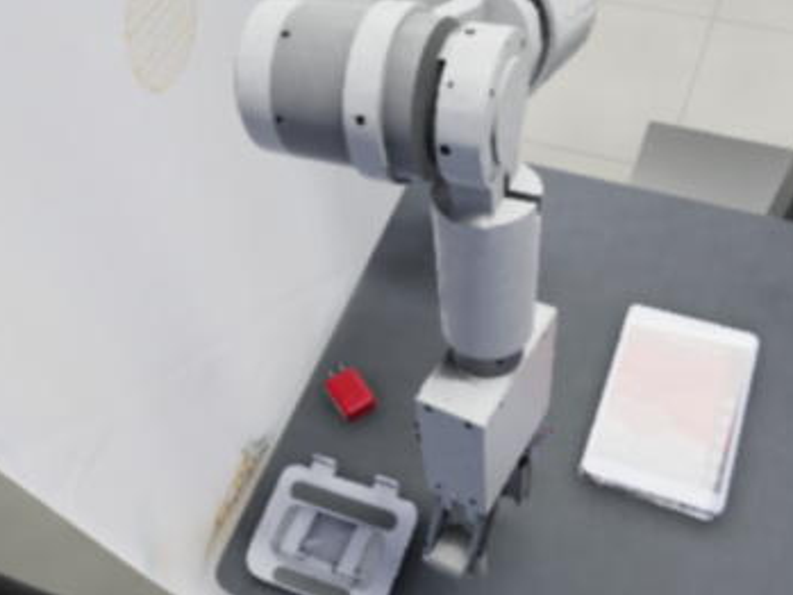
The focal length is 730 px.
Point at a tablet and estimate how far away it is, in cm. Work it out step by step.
Location: (671, 359)
Endpoints: (604, 390), (740, 425)
Size in pixels = √((740 - 604)² + (425 - 390)²) = 140 px
Physical size ≈ 13.2 cm
Depth = focal length × physical size / size in pixels = 730 × 13.2 / 140 = 68.8 cm
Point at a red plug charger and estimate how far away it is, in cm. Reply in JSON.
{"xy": [344, 384], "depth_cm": 75.4}
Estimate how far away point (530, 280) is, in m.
0.329
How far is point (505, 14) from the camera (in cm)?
33.2
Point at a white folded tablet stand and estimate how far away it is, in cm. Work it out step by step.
Location: (348, 523)
Endpoints: (266, 506), (401, 559)
Size in pixels = √((401 - 266)² + (559 - 506)²) = 145 px
Physical size ≈ 14.3 cm
Depth = focal length × physical size / size in pixels = 730 × 14.3 / 145 = 72.0 cm
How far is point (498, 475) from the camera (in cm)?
42.4
